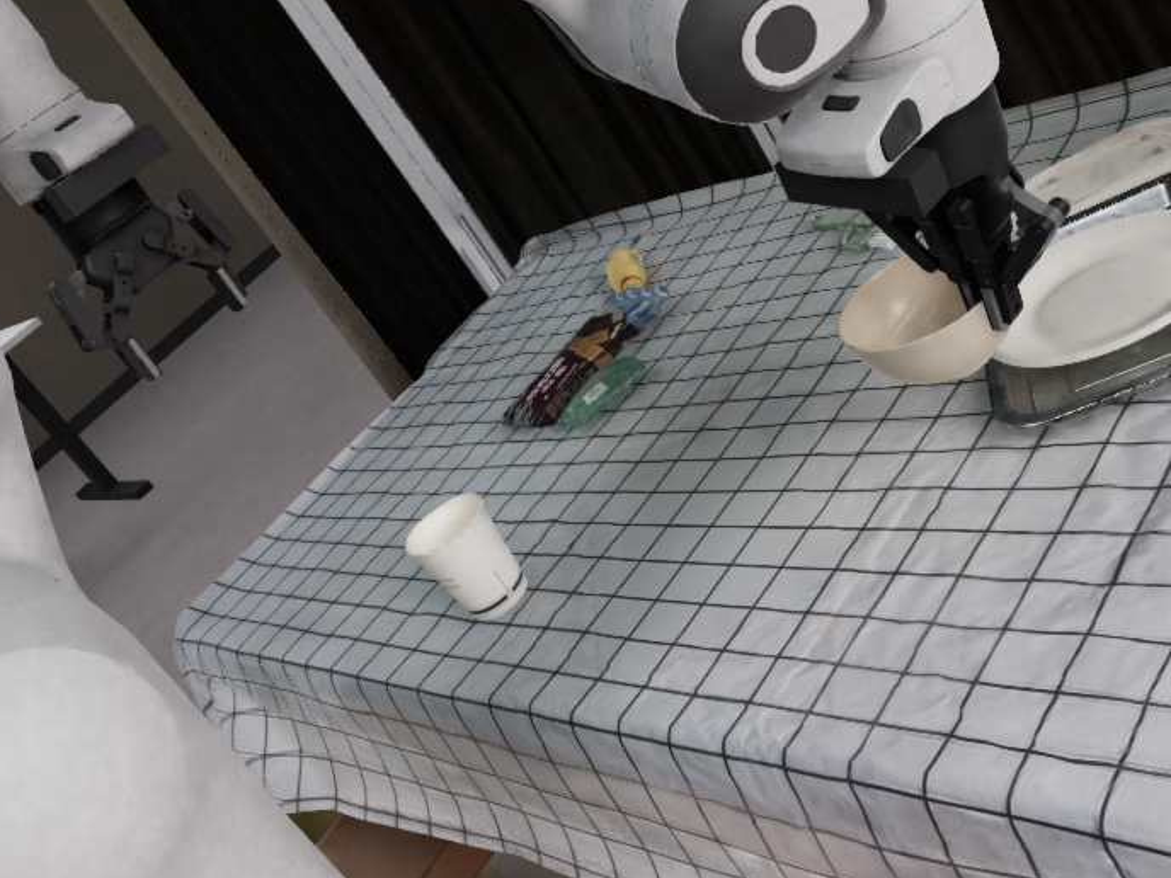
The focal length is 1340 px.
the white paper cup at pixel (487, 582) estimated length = 10.3cm.
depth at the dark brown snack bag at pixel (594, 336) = 137.0cm.
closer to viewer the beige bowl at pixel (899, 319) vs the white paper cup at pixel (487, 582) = The beige bowl.
